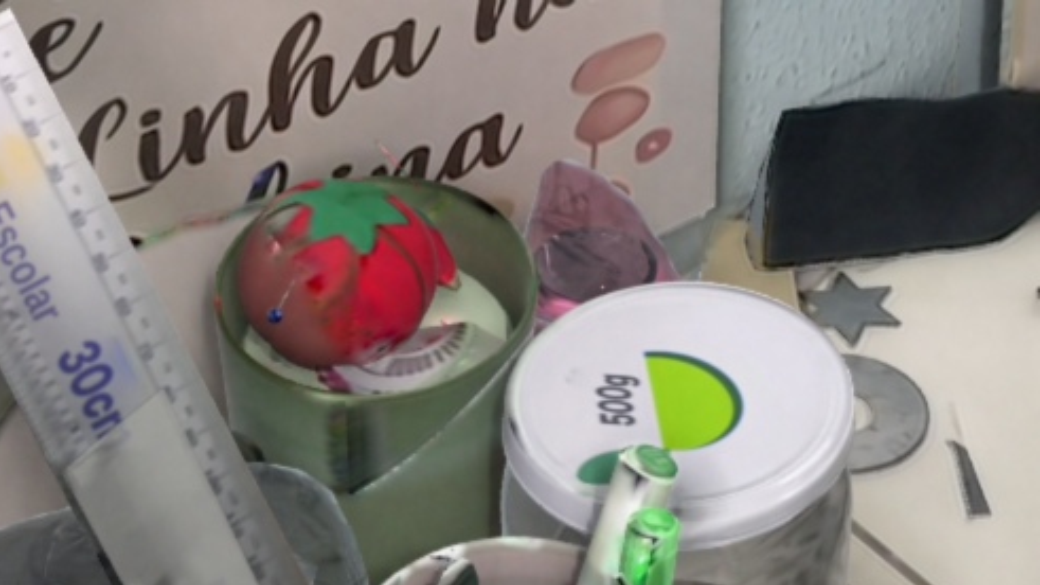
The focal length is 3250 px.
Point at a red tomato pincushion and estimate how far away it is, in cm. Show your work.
Pixel: (335, 270)
Edge pixels: (267, 203), (408, 339)
Size in the image = √((408 - 267)² + (339 - 203)²) = 196 px
Physical size ≈ 4.8 cm
Depth = focal length × physical size / size in the image = 3250 × 4.8 / 196 = 79.6 cm
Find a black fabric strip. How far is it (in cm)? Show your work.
Pixel: (983, 176)
Edge pixels: (894, 97), (905, 253)
Size in the image = √((905 - 894)² + (253 - 97)²) = 156 px
Physical size ≈ 4.7 cm
Depth = focal length × physical size / size in the image = 3250 × 4.7 / 156 = 97.9 cm
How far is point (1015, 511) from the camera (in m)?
0.897
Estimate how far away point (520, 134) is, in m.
0.888
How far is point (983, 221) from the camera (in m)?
0.980
